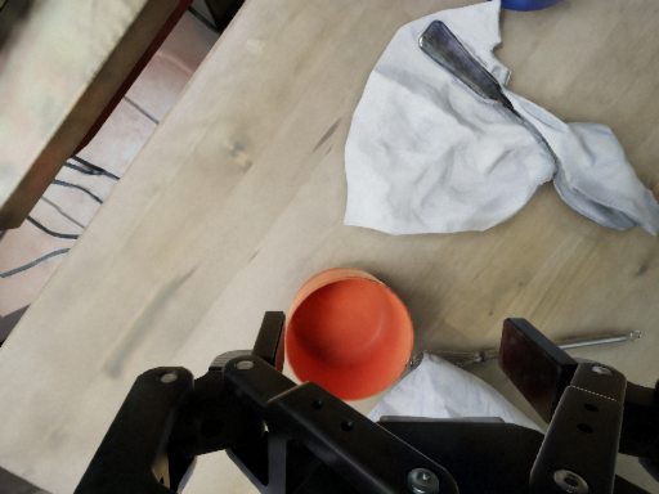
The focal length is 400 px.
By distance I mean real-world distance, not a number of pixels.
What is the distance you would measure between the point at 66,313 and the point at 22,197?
113 mm

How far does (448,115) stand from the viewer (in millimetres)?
243

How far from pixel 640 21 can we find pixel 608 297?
0.612 feet

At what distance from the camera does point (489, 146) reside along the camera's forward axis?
255mm

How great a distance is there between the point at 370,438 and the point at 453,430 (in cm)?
2.5

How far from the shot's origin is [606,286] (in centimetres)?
28.9

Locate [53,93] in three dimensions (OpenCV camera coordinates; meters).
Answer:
(-0.194, -0.108, 0.283)

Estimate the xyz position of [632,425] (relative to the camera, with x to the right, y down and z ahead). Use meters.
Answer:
(0.084, 0.049, 0.111)

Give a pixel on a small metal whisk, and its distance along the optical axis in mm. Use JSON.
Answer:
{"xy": [606, 338], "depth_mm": 288}

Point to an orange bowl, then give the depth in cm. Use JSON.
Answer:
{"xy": [349, 355], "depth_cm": 27.2}

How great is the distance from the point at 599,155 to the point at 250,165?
215 millimetres

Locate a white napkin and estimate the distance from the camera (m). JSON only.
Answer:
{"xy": [424, 146], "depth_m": 0.257}

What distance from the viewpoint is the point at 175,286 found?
262mm

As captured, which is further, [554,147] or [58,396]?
[58,396]

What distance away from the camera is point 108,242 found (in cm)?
25.3

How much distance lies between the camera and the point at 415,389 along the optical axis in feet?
0.80

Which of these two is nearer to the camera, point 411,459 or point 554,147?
point 411,459

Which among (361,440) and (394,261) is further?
(394,261)

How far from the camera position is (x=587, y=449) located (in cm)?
7.6

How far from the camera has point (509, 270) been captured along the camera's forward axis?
0.28 meters
